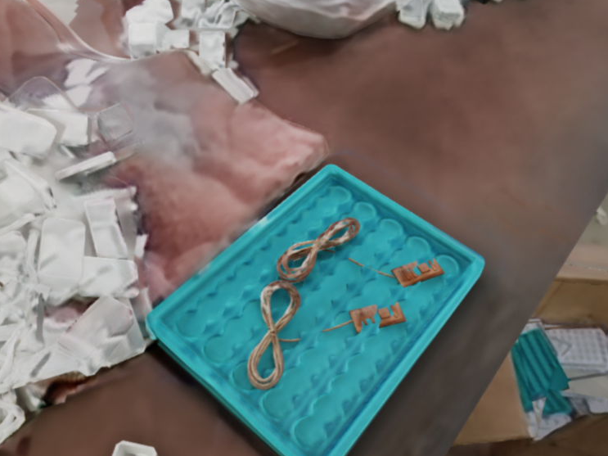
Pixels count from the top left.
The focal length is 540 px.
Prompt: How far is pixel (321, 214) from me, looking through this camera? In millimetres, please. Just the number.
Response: 271

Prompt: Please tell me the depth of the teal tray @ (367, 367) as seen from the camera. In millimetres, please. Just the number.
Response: 224

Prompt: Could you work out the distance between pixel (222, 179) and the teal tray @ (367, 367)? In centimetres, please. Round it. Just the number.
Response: 11

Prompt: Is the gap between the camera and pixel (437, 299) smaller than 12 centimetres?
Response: No.

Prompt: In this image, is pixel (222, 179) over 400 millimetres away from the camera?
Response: No.

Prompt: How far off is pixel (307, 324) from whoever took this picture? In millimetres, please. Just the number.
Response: 232

